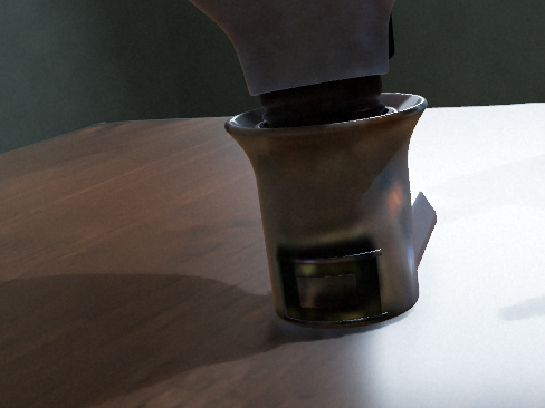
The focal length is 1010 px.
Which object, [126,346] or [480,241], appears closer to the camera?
[126,346]

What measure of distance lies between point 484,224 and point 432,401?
4.47 inches

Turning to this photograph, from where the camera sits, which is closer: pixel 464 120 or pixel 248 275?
pixel 248 275

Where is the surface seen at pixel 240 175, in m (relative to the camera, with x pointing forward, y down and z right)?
(0.388, -0.011, -0.012)

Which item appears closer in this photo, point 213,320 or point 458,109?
point 213,320

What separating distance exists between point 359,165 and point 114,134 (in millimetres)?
357

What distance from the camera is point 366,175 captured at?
7.96 inches

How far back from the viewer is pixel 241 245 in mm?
287

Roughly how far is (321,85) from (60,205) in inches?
7.69

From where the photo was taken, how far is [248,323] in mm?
223

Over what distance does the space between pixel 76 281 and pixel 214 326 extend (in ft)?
0.21

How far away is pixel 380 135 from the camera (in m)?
0.20

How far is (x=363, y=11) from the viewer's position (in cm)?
20.0

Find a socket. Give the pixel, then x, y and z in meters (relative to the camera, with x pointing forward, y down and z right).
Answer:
[360,244], at (0.205, 0.008, 0.018)

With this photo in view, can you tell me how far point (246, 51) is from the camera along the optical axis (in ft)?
0.68

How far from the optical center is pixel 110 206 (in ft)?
1.19

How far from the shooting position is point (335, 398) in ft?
0.58

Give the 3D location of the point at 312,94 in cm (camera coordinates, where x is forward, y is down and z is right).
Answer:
(20.2, -2.2, 0.8)
